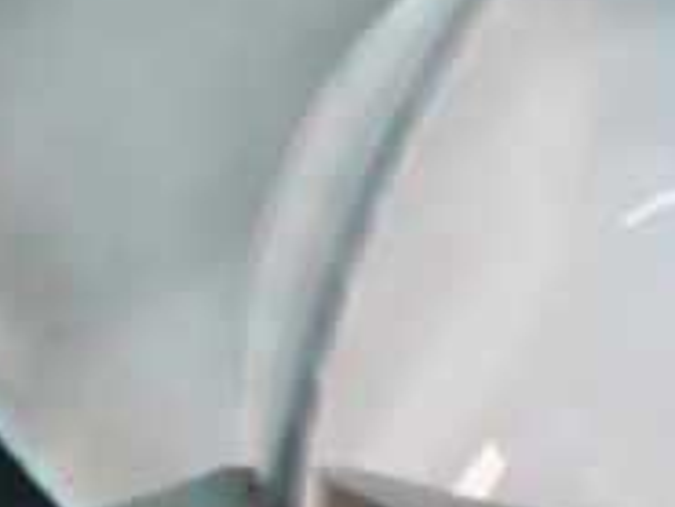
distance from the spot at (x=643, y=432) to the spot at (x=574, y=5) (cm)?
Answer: Approximately 6.8 centimetres
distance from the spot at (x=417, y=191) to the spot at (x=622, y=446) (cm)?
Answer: Approximately 6.5 centimetres
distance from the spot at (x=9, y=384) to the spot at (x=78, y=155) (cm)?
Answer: Approximately 3.2 centimetres
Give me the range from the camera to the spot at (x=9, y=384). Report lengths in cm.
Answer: Approximately 23.8 centimetres
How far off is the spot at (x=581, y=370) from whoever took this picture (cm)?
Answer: Approximately 27.3 centimetres
